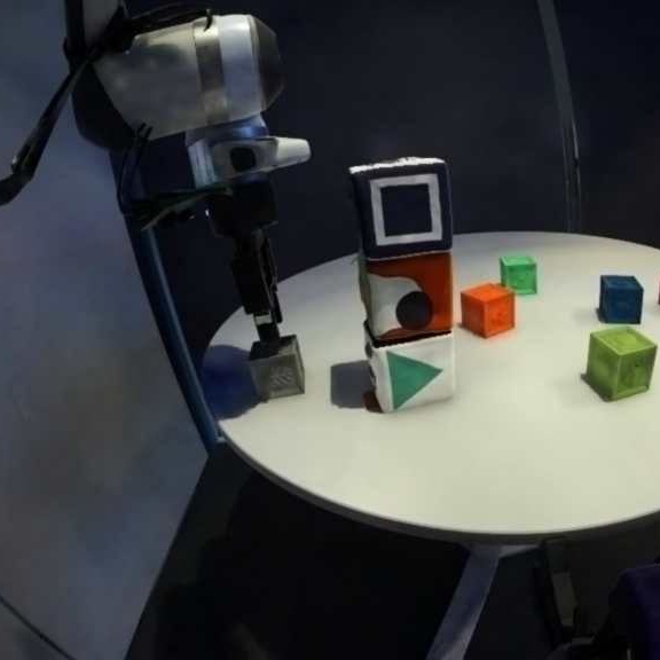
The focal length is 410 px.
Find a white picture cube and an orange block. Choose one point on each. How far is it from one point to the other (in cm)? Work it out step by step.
White picture cube: pixel (407, 368), depth ≈ 38.2 cm
Orange block: pixel (494, 308), depth ≈ 50.6 cm
Offset in the image plane ≈ 15.0 cm
Depth offset = 50.6 − 38.2 = 12.4 cm
Total distance = √(offset in the image plane² + depth offset²) = √(15.0² + 12.4²) = 19.5 cm
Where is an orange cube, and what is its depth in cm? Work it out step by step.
Location: (416, 293)
Edges: (404, 256), (407, 335)
Span in pixels = √((407 − 404)² + (335 − 256)²) = 79 px
True span ≈ 7.3 cm
Depth = focal length × true span / span in pixels = 410 × 7.3 / 79 = 37.9 cm
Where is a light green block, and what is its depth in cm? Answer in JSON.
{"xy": [610, 351], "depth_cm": 33.6}
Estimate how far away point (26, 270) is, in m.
0.725
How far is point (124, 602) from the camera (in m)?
0.811
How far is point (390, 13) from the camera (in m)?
0.982
